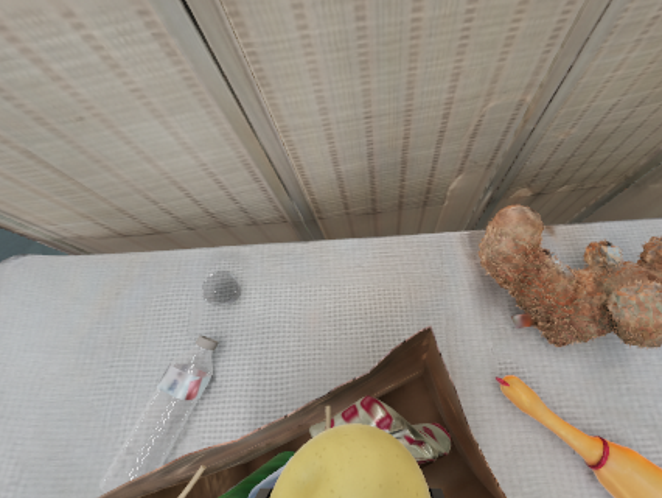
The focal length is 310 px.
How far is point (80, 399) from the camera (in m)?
0.470
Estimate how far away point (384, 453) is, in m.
0.130
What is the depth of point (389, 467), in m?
0.124
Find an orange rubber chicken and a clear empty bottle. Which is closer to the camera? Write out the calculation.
Orange rubber chicken: pixel (641, 478), depth ≈ 37.1 cm
Clear empty bottle: pixel (163, 413), depth ≈ 41.3 cm
Depths: 37.1 < 41.3
Closer: orange rubber chicken
